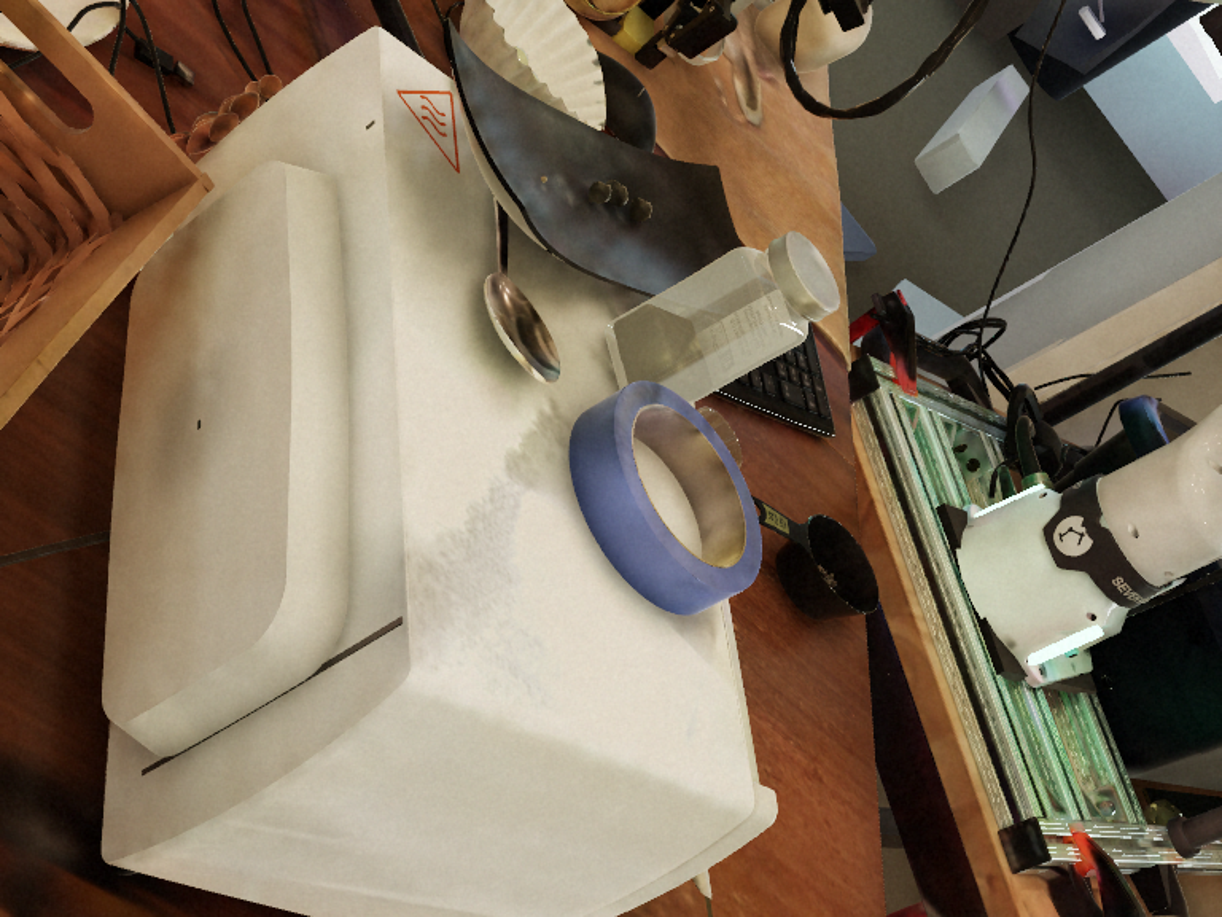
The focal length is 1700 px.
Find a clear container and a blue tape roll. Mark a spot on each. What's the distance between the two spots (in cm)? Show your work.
Clear container: pixel (734, 339), depth: about 77.9 cm
Blue tape roll: pixel (686, 575), depth: about 73.1 cm
Gap in the image plane: about 10.8 cm
Depth gap = 77.9 - 73.1 = 4.8 cm
Total distance = sqrt(gap in the image plane^2 + depth gap^2) = sqrt(10.8^2 + 4.8^2) = 11.8 cm
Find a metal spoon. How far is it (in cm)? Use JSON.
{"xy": [527, 347], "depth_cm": 74.8}
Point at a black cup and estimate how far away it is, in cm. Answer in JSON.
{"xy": [837, 540], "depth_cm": 133.3}
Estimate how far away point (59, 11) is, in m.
0.923
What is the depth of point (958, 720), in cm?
150.9
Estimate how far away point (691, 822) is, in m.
0.725
